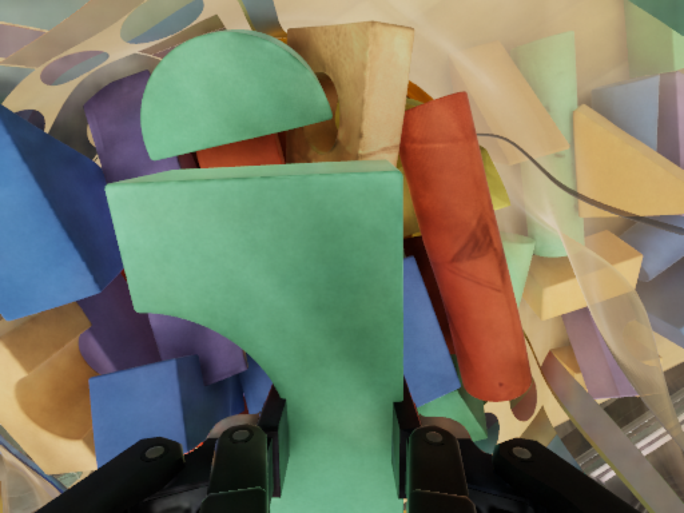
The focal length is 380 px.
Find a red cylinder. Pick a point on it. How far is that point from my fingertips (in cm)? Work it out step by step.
Where the fingertips would meet: at (339, 391), depth ≈ 13.9 cm
Red cylinder: at (478, 327), depth ≈ 18.6 cm
Ahead = object depth - fingertip depth = 18.6 - 13.9 = 4.7 cm
Right of the fingertips ≈ 6.8 cm
Down from the fingertips ≈ -1.4 cm
Distance = √(ahead² + right² + down²) = √(4.7² + 6.8² + (-1.4)²) = 8.4 cm
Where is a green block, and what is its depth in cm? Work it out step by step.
Position in the image: (201, 79)
Opposite edges: (141, 106), (309, 67)
Apparent span = √((309 - 141)² + (106 - 67)²) = 172 px
True span ≈ 6.8 cm
Depth = focal length × true span / apparent span = 380 × 6.8 / 172 = 15.0 cm
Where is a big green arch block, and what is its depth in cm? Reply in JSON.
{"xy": [218, 241], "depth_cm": 9.8}
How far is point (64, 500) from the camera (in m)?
0.073
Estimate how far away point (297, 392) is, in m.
0.112
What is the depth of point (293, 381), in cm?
11.1
